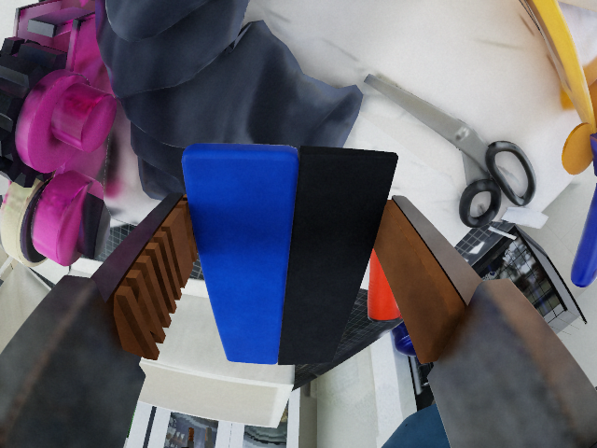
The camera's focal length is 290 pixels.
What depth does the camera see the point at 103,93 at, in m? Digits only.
0.119
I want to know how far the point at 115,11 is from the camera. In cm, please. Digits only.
7.3
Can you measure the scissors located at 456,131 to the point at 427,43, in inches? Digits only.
2.7
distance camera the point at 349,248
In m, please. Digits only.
0.073
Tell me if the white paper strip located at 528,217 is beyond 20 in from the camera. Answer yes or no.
No.
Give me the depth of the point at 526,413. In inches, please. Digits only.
0.8
